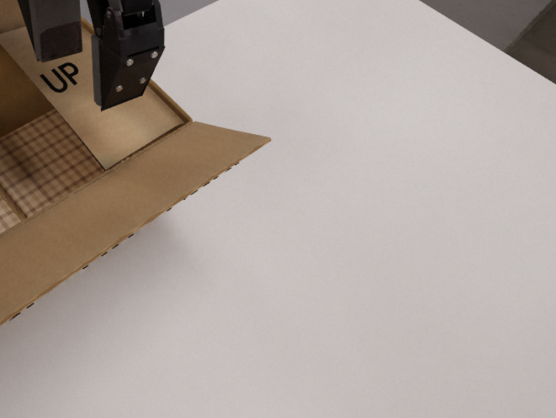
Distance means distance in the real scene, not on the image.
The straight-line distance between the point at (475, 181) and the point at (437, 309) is 0.15 m.
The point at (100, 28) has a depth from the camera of 0.21 m.
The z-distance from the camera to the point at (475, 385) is 0.39 m.
